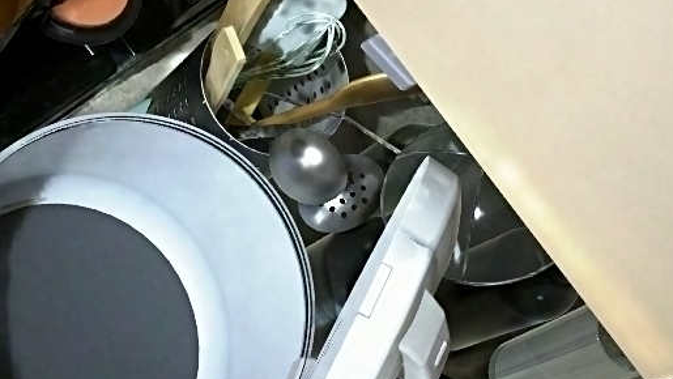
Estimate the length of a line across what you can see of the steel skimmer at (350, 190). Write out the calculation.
Real span ≈ 6.7 cm
Endpoints: (315, 229), (377, 163)
Span in pixels = √((377 - 315)² + (229 - 163)²) = 91 px
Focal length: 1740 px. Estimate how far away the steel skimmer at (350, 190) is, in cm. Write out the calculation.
Depth = focal length · real span / span in pixels = 1740 · 6.7 / 91 = 128.1 cm
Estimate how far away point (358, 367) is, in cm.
92.4
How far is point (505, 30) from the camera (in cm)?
76.7
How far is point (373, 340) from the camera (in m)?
0.93
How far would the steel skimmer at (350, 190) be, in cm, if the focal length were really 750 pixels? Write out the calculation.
Depth = focal length · real span / span in pixels = 750 · 6.7 / 91 = 55.2 cm
